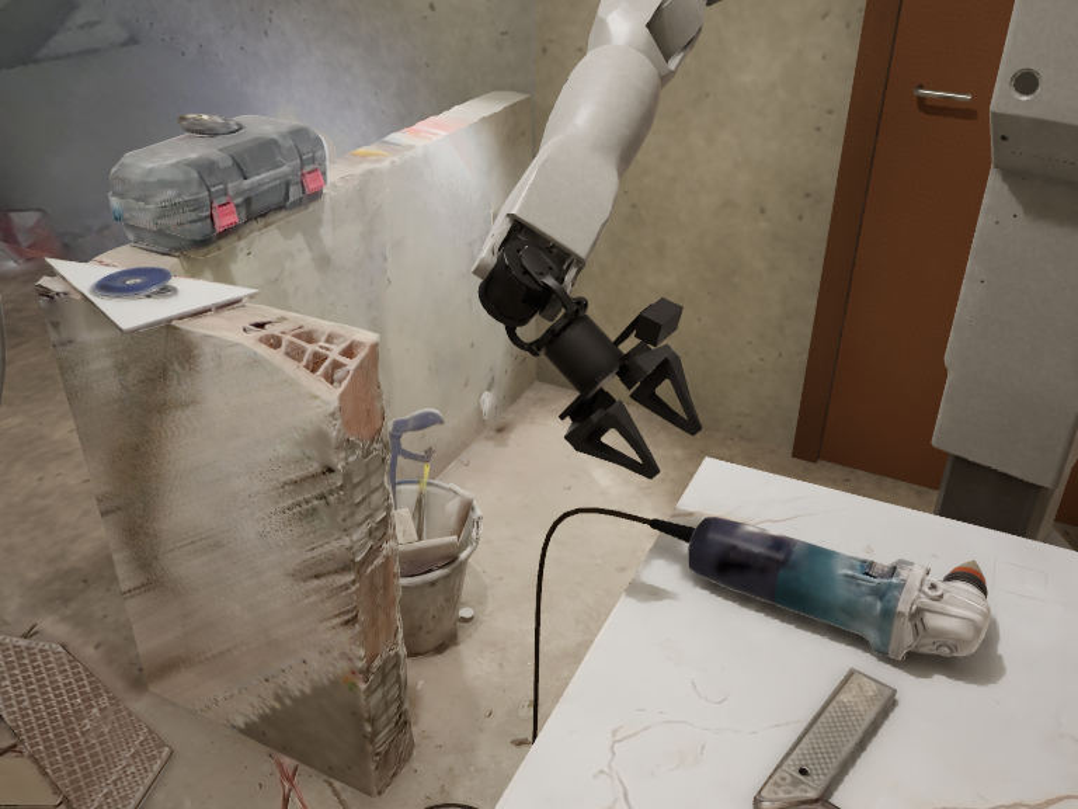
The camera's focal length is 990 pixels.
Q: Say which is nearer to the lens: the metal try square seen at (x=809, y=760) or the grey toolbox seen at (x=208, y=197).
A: metal try square
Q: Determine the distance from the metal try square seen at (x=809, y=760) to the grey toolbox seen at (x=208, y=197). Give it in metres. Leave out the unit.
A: 1.26
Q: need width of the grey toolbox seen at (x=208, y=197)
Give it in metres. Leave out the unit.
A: 0.38
